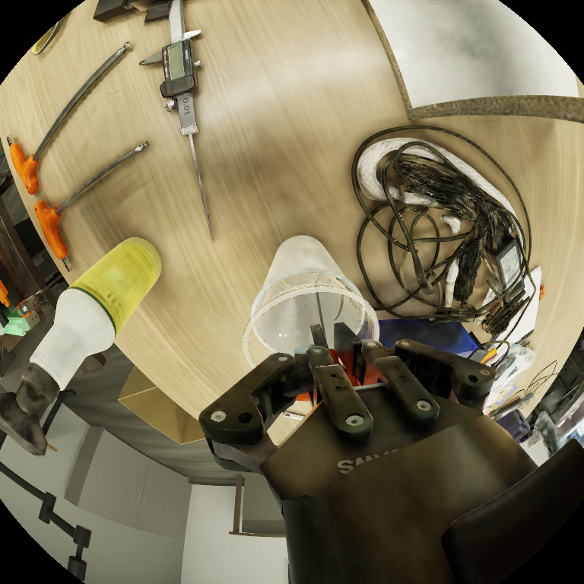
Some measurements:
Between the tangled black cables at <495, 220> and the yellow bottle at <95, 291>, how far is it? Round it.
It comes to 43 centimeters.
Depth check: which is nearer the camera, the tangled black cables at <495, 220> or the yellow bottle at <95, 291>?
The yellow bottle is nearer.
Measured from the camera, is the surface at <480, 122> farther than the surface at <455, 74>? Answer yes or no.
Yes
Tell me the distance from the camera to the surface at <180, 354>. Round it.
The camera is 36 centimeters from the surface at <180, 354>.
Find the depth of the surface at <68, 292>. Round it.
Looks like 15 centimeters.
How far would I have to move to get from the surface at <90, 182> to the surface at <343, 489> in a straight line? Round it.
That's roughly 34 centimeters.
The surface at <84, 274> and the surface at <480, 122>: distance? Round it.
~46 centimeters
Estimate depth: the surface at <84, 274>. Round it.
It's about 17 centimeters away.
